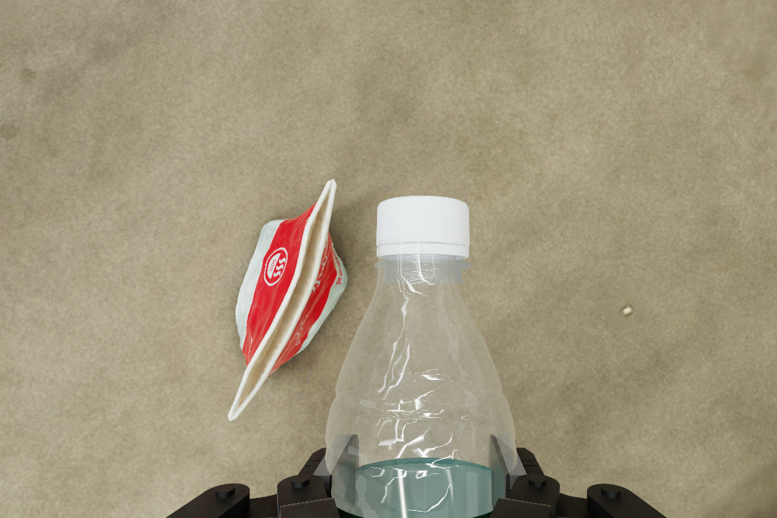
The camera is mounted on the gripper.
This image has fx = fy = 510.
How far is the squashed red paper container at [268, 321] in front of your fingers, counting only the gripper's forward direction? -> 18.8 cm
What vertical jog, in the tool frame, puts the fingertips in line with the squashed red paper container? -> 2.6 cm up
L/R offset to the squashed red paper container from the tips? -> 11.6 cm to the left
